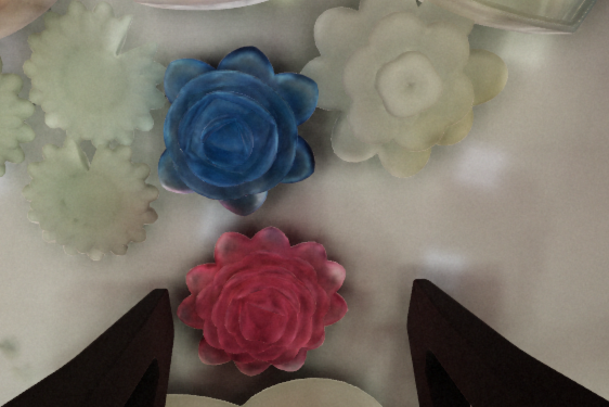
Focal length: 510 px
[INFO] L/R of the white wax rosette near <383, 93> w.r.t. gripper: right
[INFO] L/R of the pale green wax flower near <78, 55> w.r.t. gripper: left
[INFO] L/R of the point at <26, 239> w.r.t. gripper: left
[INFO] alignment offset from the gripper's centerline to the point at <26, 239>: left by 5.9 cm, then up by 1.2 cm
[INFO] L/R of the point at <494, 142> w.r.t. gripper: right
